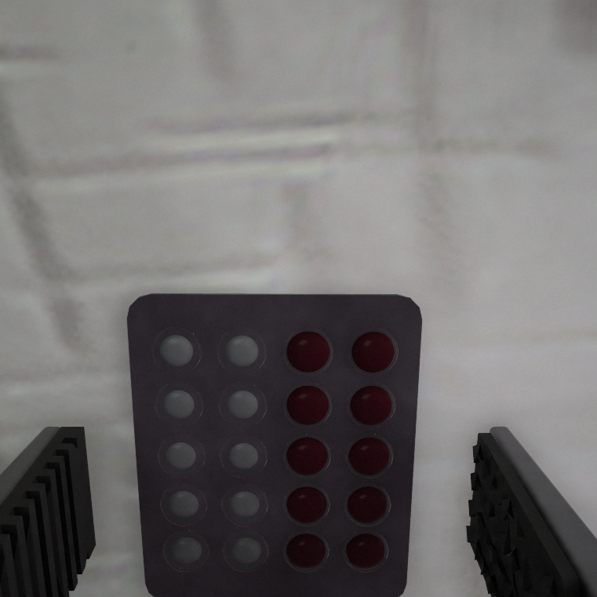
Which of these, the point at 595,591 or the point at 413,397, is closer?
the point at 595,591

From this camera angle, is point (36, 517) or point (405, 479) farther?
point (405, 479)

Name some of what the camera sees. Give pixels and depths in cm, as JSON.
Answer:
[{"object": "pill blister pack", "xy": [257, 427], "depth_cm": 11.8}]

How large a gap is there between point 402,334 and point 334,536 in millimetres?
43

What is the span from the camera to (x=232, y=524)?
0.124 metres

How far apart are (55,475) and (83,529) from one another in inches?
0.73

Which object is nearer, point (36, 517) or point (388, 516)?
point (36, 517)

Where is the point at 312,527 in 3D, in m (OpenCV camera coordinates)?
(0.003, 0.044, 0.124)

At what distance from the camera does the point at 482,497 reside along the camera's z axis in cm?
10.8

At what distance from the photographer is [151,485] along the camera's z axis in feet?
0.399

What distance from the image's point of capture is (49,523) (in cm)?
9.7

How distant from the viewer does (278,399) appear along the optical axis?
0.117m

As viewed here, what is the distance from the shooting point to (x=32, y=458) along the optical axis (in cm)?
10.2

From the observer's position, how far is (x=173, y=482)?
4.78 inches

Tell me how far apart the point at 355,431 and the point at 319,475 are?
1.1 centimetres

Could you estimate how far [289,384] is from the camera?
116 mm

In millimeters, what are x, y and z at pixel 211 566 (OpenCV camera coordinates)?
(-17, 53, 127)
